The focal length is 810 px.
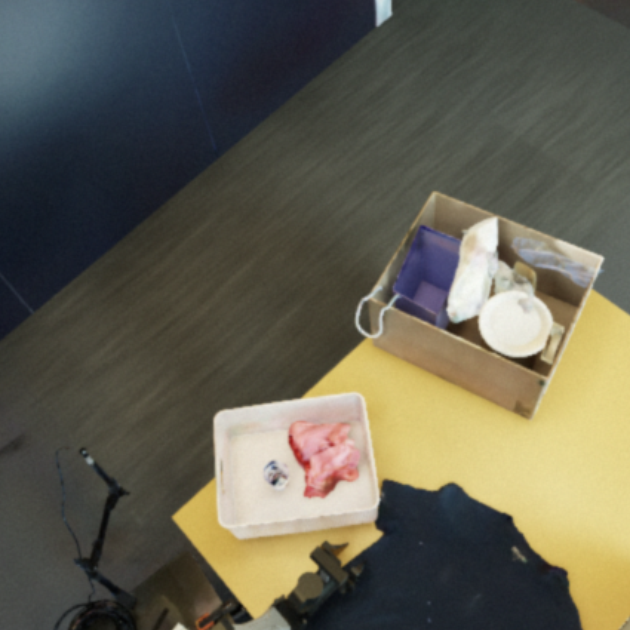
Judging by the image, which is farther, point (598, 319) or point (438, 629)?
point (598, 319)

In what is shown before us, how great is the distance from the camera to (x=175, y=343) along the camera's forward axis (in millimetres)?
3202

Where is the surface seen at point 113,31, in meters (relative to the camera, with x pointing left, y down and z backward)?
(0.696, -0.977, -2.705)

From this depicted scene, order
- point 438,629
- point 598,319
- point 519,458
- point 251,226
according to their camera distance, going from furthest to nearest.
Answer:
point 251,226, point 598,319, point 519,458, point 438,629

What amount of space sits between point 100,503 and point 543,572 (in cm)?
160.0

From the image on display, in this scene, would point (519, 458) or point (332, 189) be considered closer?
point (519, 458)

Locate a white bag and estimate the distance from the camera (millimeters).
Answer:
(461, 301), 2033 millimeters

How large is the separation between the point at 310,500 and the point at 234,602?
0.986 ft

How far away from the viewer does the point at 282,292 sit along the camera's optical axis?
10.706 feet

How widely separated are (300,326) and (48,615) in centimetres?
132.8

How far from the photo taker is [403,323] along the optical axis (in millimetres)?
2092

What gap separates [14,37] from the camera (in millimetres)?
2426

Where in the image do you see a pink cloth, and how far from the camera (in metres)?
[316,448], 2.120 metres

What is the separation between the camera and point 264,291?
10.741 ft

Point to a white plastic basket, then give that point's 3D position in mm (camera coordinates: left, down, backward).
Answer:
(246, 451), at (182, 357, -2195)

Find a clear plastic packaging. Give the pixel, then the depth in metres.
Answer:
[581, 276], 2.075 metres

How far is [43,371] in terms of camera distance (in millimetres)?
3197

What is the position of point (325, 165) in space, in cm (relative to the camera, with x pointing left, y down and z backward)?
(-4.5, -65.9, -354.0)

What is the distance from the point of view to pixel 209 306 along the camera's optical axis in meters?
3.265

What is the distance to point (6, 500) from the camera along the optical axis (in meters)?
2.970

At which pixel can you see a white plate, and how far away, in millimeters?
(531, 337), 2050 millimeters

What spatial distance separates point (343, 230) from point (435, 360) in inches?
51.29
